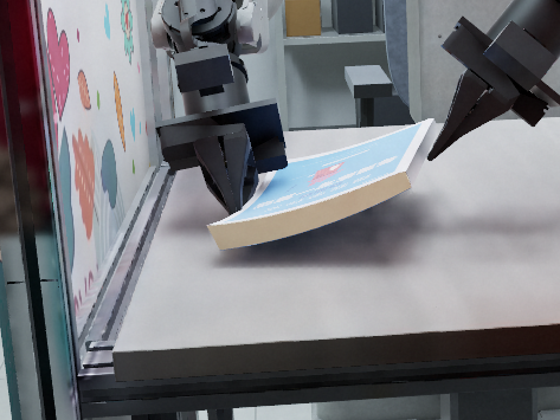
- Length of the straight line joining the point at (x=510, y=355) and the blue book near (x=393, y=155)?
- A string stretched from the point at (x=510, y=355) to the blue book near (x=393, y=155) would measure 246mm.
- Tell me how far into the scene the point at (x=264, y=320) sits, measured from the camera.
- The depth of the point at (x=264, y=320) is 749mm.
- Find which of the blue book near (x=393, y=155) and the point at (x=128, y=89) lies farther from the camera.
- In this photo, of the blue book near (x=393, y=155) and the point at (x=128, y=89), the more distant one is the point at (x=128, y=89).
- How do the point at (x=149, y=290) and the point at (x=229, y=28) compare, which is closer to the camera?
- Of the point at (x=149, y=290) and the point at (x=229, y=28), the shallower in depth is the point at (x=149, y=290).
- Estimate depth: the point at (x=510, y=355).
- Looking through the camera, the point at (x=510, y=355) is about 714mm away.
